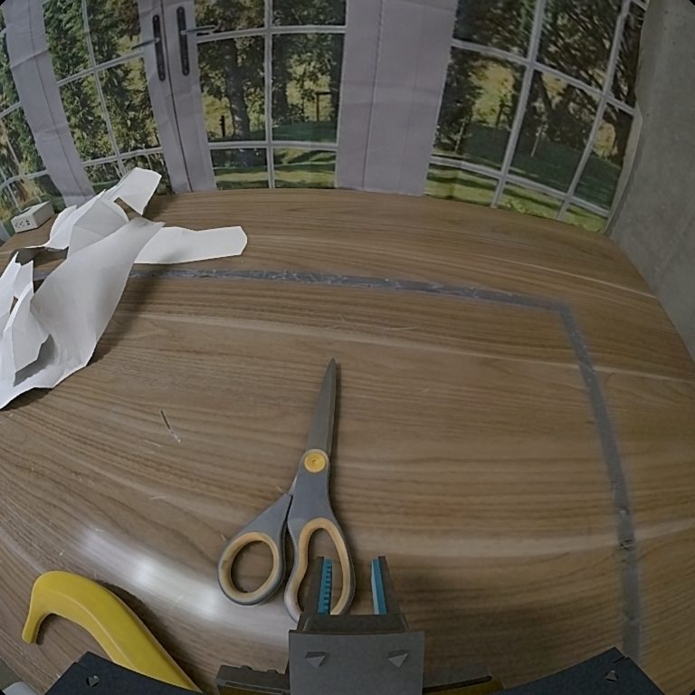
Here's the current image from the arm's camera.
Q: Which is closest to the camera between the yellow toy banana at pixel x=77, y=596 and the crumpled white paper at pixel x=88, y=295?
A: The closer one is the yellow toy banana.
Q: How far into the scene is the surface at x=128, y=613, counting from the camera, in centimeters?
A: Maybe 12.6 centimeters.
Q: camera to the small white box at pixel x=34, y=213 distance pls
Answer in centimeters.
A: It's about 54.1 centimeters away.
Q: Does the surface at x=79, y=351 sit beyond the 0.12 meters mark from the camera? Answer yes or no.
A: yes
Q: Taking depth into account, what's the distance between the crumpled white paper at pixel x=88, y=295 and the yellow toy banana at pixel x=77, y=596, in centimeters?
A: About 27.9 centimeters apart.
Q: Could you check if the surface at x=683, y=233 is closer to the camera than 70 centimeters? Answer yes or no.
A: yes
